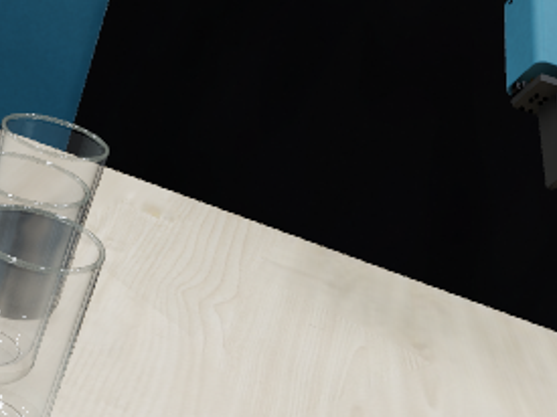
Which one is more distant from the lens: the spot at (428, 405) or the spot at (430, 217)?
=> spot at (430, 217)
Which one is more distant from the lens: the spot at (244, 237) or the spot at (114, 296)?
=> spot at (244, 237)
Which one is more distant from the lens: the spot at (308, 316) or the spot at (464, 41)?
=> spot at (464, 41)
Checking: how far is the spot at (416, 37) from my camera right now? Give it in cm. Leave out the unit.
=> 155.1
